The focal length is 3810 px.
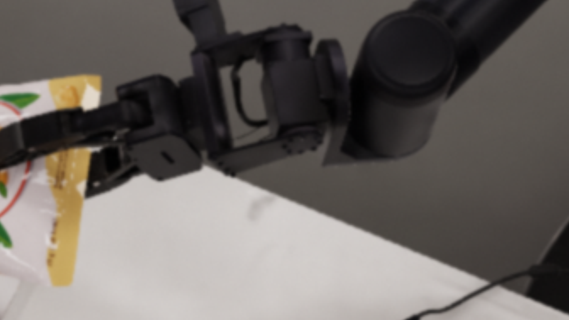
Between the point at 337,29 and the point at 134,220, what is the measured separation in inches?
42.22

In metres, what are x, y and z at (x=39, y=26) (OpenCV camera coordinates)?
(-0.273, -0.149, 4.237)

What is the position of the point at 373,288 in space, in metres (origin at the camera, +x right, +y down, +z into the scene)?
(0.075, 0.109, 3.237)

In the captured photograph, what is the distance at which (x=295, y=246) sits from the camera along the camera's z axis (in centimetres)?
324.9

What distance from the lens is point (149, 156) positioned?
3037 millimetres

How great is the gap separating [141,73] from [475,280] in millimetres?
1038

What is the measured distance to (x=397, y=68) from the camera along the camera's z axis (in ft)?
9.839

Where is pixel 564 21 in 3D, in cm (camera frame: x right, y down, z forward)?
(31.7, -15.7, 432.1)

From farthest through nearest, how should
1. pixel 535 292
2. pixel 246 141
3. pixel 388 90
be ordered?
pixel 246 141
pixel 535 292
pixel 388 90

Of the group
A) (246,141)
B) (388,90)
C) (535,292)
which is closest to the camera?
(388,90)

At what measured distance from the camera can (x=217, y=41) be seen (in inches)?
119.84

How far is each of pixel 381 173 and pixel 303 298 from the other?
0.974 m

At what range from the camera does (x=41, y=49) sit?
4221 millimetres

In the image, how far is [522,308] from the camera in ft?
10.642

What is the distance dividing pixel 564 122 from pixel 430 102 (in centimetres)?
125.4

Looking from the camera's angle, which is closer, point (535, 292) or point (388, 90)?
point (388, 90)

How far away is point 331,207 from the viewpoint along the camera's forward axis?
415.8 centimetres

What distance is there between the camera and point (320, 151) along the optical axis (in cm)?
307.6

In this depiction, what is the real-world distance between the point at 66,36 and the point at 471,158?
0.469 m

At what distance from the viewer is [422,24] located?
3.012 metres

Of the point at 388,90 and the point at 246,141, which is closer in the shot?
the point at 388,90

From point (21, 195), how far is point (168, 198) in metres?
0.242

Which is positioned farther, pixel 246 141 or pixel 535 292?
pixel 246 141
